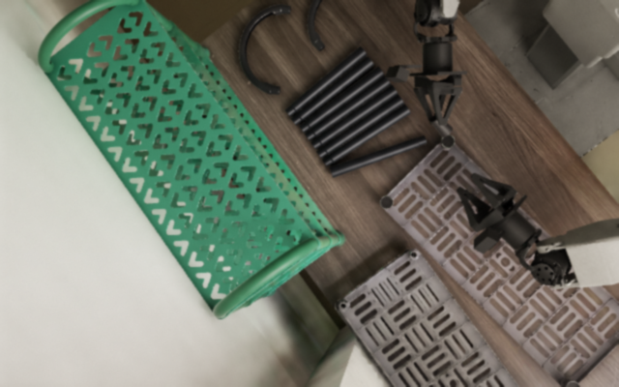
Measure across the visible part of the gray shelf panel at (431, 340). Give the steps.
Real size ≈ 20.5 cm
Edge pixels: (385, 375), (467, 315)
Size in the image = √((467 − 385)² + (375 − 315)²) = 102 px
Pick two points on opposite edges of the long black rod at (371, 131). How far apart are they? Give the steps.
Real size ≈ 21.0 cm
Edge pixels: (324, 163), (408, 108)
Size in the image = √((408 − 324)² + (163 − 108)²) = 100 px
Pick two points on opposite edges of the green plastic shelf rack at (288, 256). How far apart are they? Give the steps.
Real size ≈ 53.3 cm
Edge pixels: (81, 4), (284, 282)
Size in the image = √((284 − 81)² + (282 − 4)²) = 344 px
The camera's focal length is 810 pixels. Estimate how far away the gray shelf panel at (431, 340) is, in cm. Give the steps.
Distance from the camera = focal length × real size / size in the image = 810 × 20.5 / 102 = 162.8 cm
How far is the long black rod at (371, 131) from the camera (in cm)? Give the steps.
Distance from the camera = focal length × real size / size in the image = 810 × 21.0 / 100 = 170.1 cm
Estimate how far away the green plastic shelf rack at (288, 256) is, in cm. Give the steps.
Distance from the camera = focal length × real size / size in the image = 810 × 53.3 / 344 = 125.5 cm
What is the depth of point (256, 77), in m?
1.76
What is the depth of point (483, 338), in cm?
162.1
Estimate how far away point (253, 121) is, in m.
1.69
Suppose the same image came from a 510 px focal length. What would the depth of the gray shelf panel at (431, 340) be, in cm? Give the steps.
Distance from the camera = focal length × real size / size in the image = 510 × 20.5 / 102 = 102.5 cm
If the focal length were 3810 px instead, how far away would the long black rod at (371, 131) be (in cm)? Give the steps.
Distance from the camera = focal length × real size / size in the image = 3810 × 21.0 / 100 = 800.1 cm
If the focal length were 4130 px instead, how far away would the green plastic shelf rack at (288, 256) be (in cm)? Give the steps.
Distance from the camera = focal length × real size / size in the image = 4130 × 53.3 / 344 = 639.9 cm
